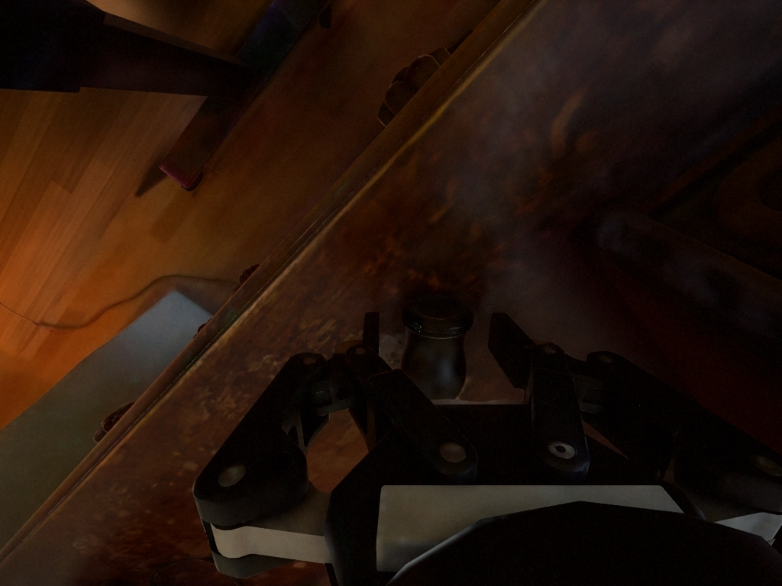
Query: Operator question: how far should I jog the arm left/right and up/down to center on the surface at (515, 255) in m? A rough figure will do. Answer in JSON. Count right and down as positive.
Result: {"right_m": 0.04, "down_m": -0.04}
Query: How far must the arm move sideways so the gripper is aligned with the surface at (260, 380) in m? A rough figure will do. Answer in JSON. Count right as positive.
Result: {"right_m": -0.11}
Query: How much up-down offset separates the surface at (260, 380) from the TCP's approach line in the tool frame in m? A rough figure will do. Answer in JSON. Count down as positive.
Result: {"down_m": 0.05}
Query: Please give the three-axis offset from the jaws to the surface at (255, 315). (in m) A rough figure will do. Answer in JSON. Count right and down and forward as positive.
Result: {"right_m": -0.10, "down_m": 0.00, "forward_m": 0.01}
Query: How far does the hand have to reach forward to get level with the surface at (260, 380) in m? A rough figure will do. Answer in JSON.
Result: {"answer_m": 0.02}
